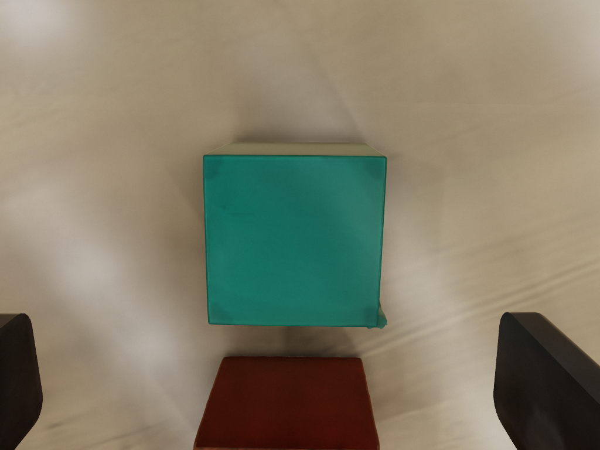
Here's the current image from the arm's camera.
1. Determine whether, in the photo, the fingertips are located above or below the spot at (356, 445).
The fingertips appear above the spot at (356, 445) in the photo.
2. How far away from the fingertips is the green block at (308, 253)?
Approximately 1.0 in.
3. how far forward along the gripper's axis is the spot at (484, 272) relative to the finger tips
Close to 2.5 in.
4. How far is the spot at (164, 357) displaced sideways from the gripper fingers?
From here, 1.7 in to the left.
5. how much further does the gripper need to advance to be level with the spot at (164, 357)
Roughly 2.6 in ahead of the tips.
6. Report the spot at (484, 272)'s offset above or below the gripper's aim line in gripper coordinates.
Move the gripper 0.4 in down.
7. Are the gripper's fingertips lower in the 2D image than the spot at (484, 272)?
Yes.
